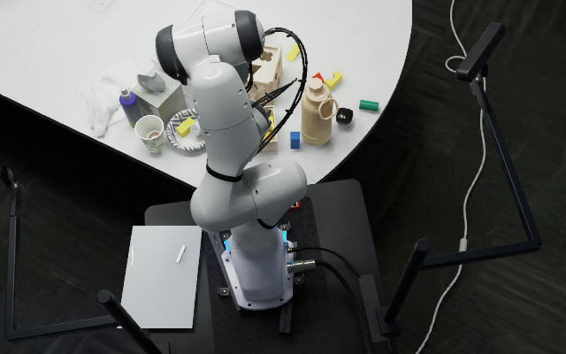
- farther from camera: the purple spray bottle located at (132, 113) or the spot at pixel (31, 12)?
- My answer is the spot at pixel (31, 12).
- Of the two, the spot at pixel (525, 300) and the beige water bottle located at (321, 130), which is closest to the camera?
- the beige water bottle located at (321, 130)
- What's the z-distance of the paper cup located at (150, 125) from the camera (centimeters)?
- 201 centimetres from the camera.
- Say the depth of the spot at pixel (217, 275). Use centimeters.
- Roughly 169 centimetres from the viewpoint.
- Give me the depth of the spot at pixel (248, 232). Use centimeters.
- I'd estimate 147 centimetres.
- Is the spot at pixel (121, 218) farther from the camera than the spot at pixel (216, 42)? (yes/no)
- Yes
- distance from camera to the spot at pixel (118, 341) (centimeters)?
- About 252 centimetres.
